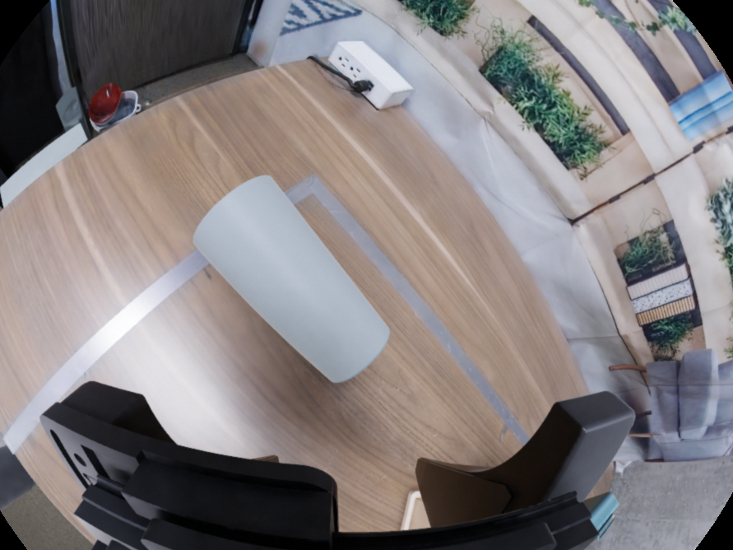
(1) distance camera the white power outlet box near 380,91
Options: 11 centimeters | 5 centimeters | 40 centimeters | 21 centimeters
Solution: 40 centimeters
(2) So how far away from us is the grey tapered cylinder near 338,343 in this picture?
Options: 22 centimeters | 4 centimeters | 12 centimeters | 7 centimeters
Solution: 22 centimeters
(3) Check whether the distance from the camera to point 387,277 exceeds 20 centimeters.
Options: Yes | No
Solution: Yes
(4) I want to know how far point 600,174 is from the white power outlet box near 380,91.
Options: 37 centimeters | 23 centimeters
Solution: 37 centimeters
(5) How far does the camera sit from point 357,109?
Options: 89 centimeters | 192 centimeters | 41 centimeters
Solution: 41 centimeters
(6) Between point 600,174 and point 426,108, which is at greater depth?
Options: point 426,108 | point 600,174
Solution: point 426,108
(7) Is point 638,390 nearer to the camera than point 80,356, or the other way round?
Options: point 80,356 | point 638,390
Solution: point 80,356
(8) So how far is the grey tapered cylinder near 338,343 from point 387,277?
Options: 9 centimeters | 14 centimeters | 6 centimeters
Solution: 14 centimeters
